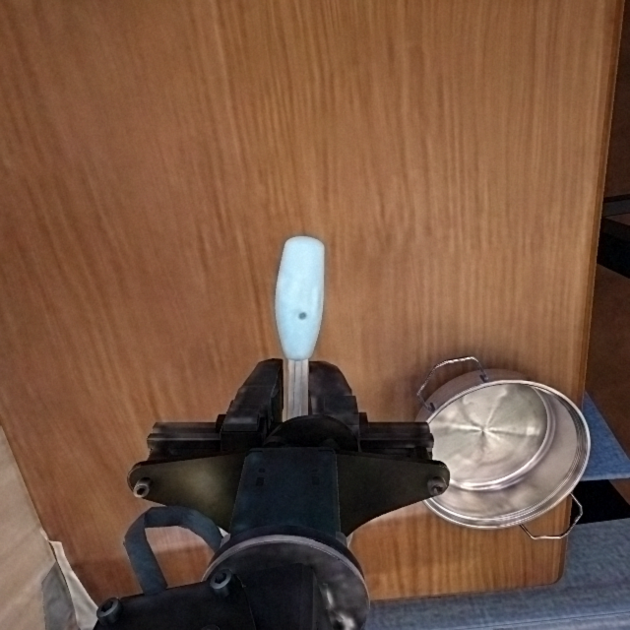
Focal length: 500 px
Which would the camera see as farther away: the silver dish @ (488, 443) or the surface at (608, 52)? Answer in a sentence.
In terms of distance to the camera, between the silver dish @ (488, 443) and the surface at (608, 52) the larger belongs to the silver dish @ (488, 443).

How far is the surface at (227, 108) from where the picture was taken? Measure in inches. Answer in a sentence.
Relative to the camera, the surface at (227, 108) sits at a depth of 9.5 inches.

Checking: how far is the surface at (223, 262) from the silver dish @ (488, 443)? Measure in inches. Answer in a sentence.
A straight line from the surface at (223, 262) to the silver dish @ (488, 443) would be 7.8 inches long.

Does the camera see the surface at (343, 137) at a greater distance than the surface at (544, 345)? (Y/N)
N

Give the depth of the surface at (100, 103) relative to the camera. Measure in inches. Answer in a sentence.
Along the camera's viewing axis, the surface at (100, 103) is 9.4 inches out.

